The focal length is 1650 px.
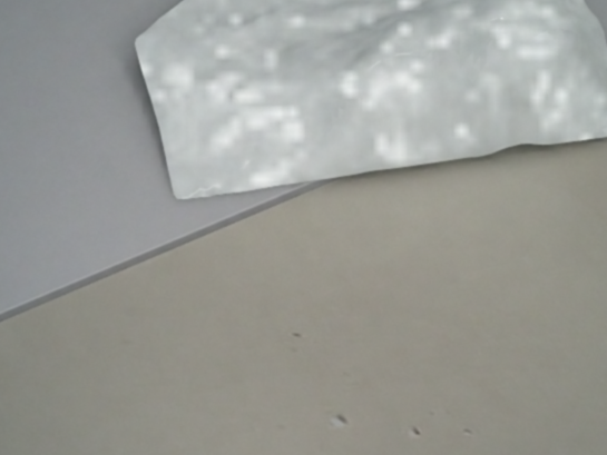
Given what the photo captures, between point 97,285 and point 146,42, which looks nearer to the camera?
point 97,285

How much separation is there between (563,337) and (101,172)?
32.6 centimetres

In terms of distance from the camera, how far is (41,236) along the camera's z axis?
107.1cm

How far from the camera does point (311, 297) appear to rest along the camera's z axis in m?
1.03

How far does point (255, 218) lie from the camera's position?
107.7 cm

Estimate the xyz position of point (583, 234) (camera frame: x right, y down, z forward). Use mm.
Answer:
(179, 4, 1057)

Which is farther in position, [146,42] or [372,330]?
[146,42]

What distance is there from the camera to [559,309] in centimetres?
101.8

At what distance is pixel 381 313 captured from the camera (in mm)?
1022

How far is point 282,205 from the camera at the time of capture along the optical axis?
3.556 ft

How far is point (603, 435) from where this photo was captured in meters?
0.96

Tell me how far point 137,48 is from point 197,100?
65 millimetres

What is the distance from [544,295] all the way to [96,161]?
314mm

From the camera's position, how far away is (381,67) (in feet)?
3.52

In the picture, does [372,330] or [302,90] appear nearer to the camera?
[372,330]

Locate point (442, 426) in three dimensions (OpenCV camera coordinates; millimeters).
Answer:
(81, 116, 966)

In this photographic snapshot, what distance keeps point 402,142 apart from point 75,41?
0.26 m
